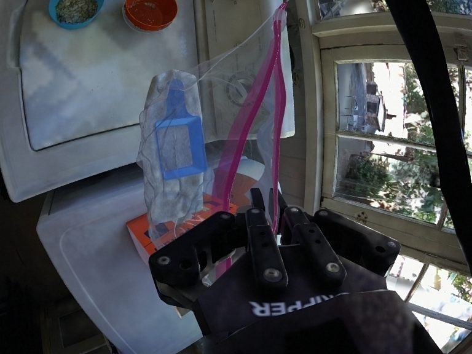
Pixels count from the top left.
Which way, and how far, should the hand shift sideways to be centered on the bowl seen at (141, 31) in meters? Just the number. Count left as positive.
0.207
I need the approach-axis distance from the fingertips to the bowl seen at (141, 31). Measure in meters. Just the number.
0.261
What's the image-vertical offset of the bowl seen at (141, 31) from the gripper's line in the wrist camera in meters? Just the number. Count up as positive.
0.245
